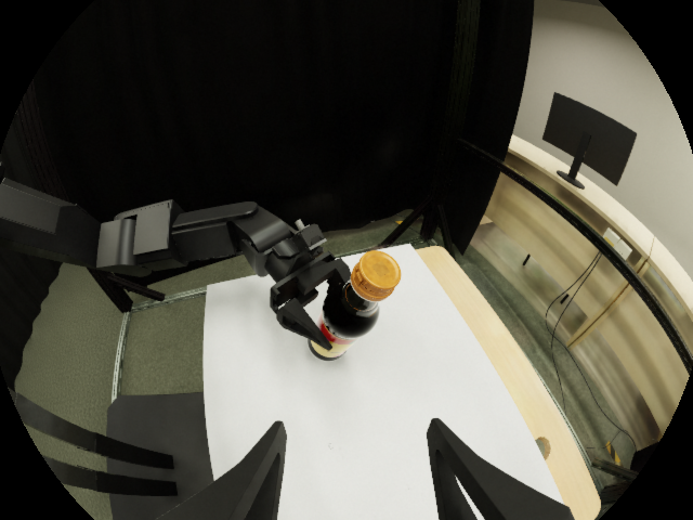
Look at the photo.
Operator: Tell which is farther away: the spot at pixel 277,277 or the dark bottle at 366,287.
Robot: spot at pixel 277,277
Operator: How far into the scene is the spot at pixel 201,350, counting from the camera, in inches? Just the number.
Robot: 41
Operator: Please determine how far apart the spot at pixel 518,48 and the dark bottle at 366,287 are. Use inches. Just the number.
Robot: 51
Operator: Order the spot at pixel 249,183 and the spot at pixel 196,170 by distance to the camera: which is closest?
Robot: spot at pixel 196,170
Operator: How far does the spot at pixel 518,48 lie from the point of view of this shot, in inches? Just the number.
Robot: 25
